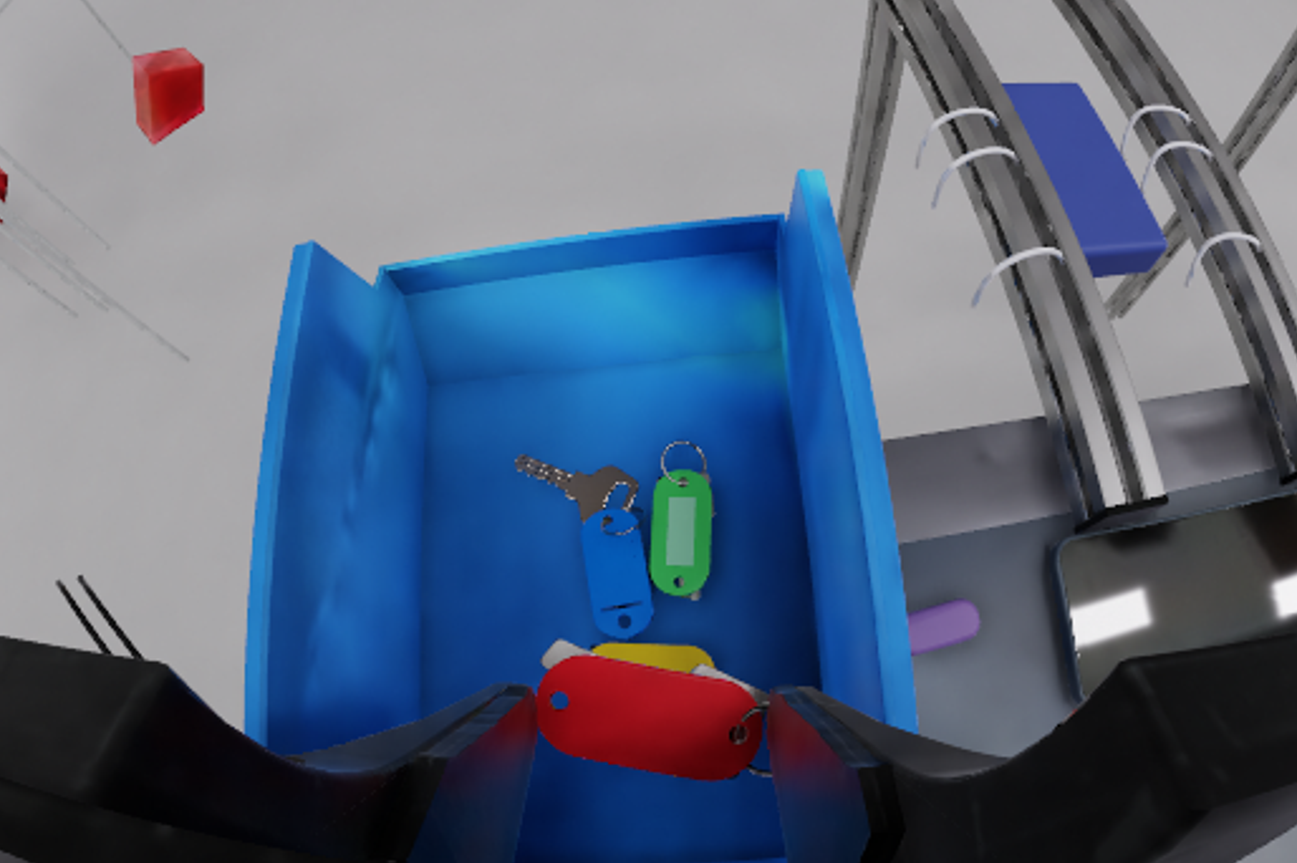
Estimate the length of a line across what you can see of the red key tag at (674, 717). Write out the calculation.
Real size ≈ 4.7 cm
Endpoints: (537, 693), (762, 733)
Size in the image = √((762 - 537)² + (733 - 693)²) = 229 px
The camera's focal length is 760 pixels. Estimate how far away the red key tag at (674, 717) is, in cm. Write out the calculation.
Distance from the camera = focal length × real size / size in the image = 760 × 4.7 / 229 = 15.6 cm
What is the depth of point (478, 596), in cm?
28.5
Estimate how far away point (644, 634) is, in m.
0.271
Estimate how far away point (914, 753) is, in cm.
9.0
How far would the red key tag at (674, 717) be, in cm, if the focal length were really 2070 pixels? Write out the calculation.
Distance from the camera = focal length × real size / size in the image = 2070 × 4.7 / 229 = 42.5 cm
